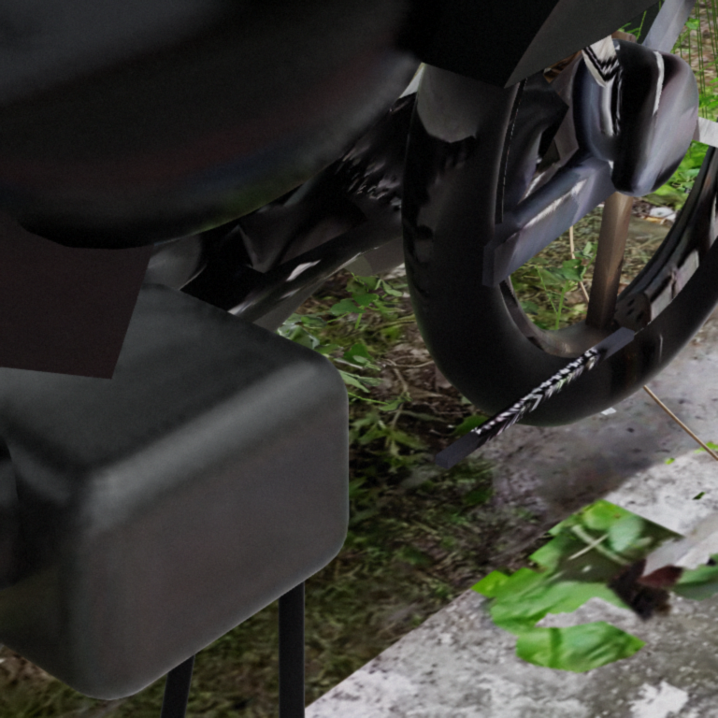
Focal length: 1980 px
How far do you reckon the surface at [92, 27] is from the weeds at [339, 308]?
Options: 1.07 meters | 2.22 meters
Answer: 1.07 meters
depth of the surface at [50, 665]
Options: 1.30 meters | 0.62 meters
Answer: 1.30 meters
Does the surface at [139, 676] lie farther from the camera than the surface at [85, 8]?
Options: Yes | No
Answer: Yes
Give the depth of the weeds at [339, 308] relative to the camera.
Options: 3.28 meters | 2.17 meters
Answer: 2.17 meters
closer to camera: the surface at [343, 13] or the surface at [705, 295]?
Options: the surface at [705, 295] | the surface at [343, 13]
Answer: the surface at [343, 13]
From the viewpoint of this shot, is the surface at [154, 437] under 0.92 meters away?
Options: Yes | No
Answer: No
